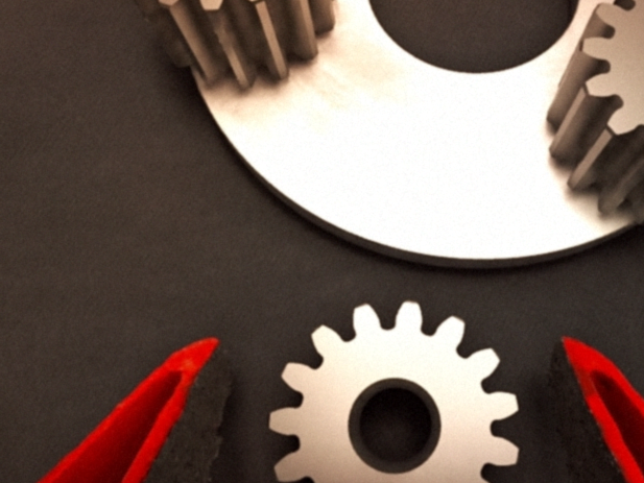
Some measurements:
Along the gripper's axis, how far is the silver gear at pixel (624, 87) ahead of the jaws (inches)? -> 0.8 inches
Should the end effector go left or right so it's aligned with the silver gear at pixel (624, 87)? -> right
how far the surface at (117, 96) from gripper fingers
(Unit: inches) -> 3.8 inches
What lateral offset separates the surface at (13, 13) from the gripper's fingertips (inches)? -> left: 3.7 inches
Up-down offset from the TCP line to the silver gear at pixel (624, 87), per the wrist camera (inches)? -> up: 2.0 inches
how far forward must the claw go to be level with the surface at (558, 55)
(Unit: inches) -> 2.2 inches
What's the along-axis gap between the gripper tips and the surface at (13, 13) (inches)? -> 2.9 inches
